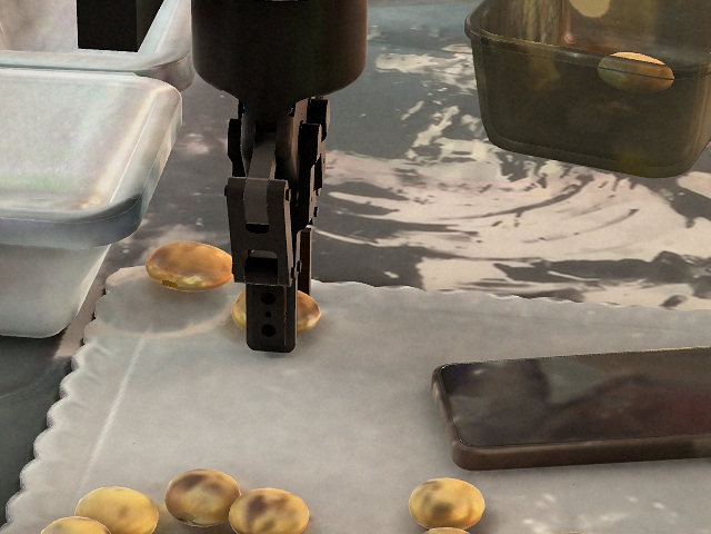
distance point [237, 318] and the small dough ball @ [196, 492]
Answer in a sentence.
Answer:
As the crow flies, point [237, 318] to the small dough ball @ [196, 492] is 15.7 cm.
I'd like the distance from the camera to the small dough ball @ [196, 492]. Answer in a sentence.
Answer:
The distance from the camera to the small dough ball @ [196, 492] is 102.6 cm.
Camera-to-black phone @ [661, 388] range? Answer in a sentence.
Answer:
Seen from the camera, the black phone @ [661, 388] lies at a depth of 111.6 cm.
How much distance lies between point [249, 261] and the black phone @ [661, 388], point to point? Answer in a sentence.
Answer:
The Euclidean distance from point [249, 261] to the black phone @ [661, 388] measures 18.4 cm.
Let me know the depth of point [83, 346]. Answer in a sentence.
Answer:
Point [83, 346] appears at a camera distance of 116.1 cm.
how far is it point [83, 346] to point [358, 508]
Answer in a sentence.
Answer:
A string stretched from point [83, 346] to point [358, 508] would measure 17.7 cm.
